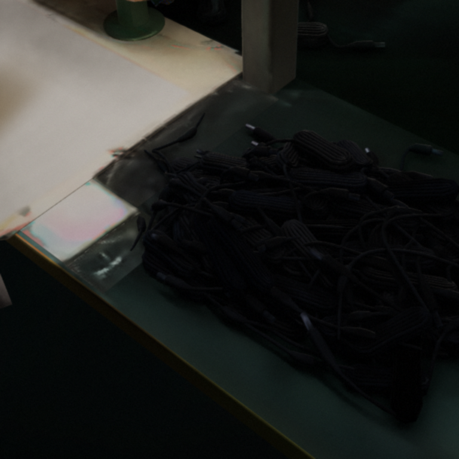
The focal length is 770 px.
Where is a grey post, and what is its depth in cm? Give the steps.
Pixel: (273, 30)
Endpoints: (242, 46), (297, 46)
Span in pixels = 297 - 242 = 55 px
Actual span: about 6.5 cm
Depth = focal length * actual span / span in pixels = 770 * 6.5 / 55 = 91.0 cm
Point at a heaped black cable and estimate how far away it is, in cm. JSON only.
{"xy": [225, 265], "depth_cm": 68.5}
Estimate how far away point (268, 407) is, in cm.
63.3
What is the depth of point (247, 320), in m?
0.678
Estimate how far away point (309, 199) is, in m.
0.744
